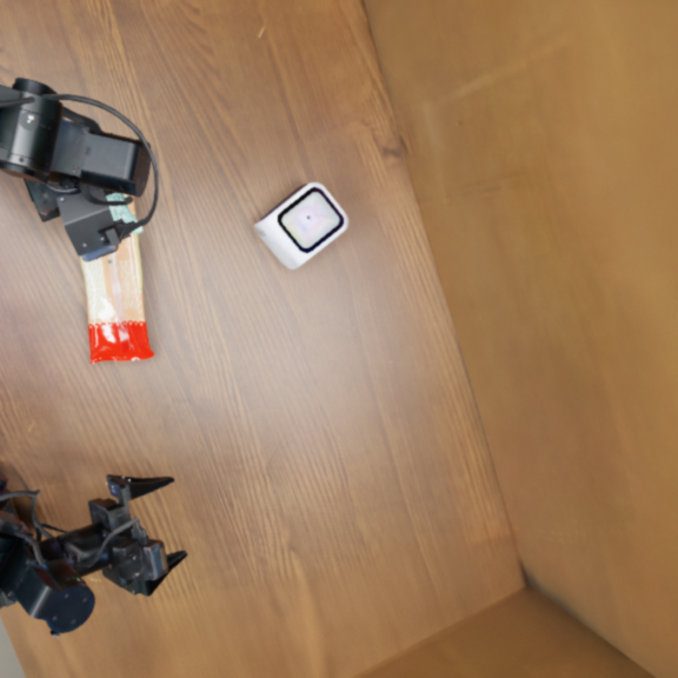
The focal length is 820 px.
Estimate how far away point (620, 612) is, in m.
1.17
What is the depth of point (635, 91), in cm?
75.9
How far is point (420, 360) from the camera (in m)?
1.37
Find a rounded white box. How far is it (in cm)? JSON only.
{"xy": [296, 233], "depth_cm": 123.3}
